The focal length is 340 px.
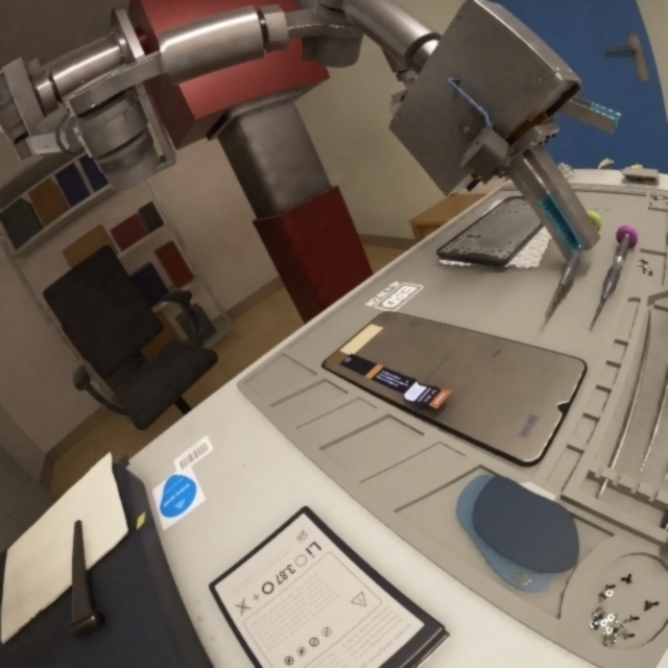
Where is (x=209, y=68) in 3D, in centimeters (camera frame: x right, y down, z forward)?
(-11.4, -24.3, 23.0)

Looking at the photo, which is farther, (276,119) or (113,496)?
(276,119)

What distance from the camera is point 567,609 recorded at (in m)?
0.065

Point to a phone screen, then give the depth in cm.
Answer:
(485, 384), 16.3 cm

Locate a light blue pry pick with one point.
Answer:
(523, 580)

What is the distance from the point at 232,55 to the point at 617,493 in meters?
0.395

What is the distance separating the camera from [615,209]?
9.98 inches

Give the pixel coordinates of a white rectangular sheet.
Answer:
(46, 557)

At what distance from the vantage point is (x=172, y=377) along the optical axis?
1156 millimetres

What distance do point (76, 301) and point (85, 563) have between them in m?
1.535

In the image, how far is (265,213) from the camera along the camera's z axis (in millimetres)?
576

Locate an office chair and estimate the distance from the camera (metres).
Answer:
[96, 326], 1.292 metres

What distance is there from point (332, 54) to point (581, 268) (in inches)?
12.25

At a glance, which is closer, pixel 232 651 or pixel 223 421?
pixel 232 651

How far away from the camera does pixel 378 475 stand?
0.147 metres

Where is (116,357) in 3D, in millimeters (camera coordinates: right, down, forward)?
(-1006, 109, 1350)

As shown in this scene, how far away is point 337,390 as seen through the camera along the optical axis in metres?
0.212

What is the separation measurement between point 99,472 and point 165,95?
54.9 centimetres

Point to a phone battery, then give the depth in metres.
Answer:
(294,576), 0.115 metres

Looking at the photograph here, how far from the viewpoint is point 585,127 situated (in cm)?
89.0

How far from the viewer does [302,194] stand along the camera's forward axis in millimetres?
544

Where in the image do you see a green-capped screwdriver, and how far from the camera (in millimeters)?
[568, 266], 179 millimeters

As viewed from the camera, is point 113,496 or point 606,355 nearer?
point 606,355
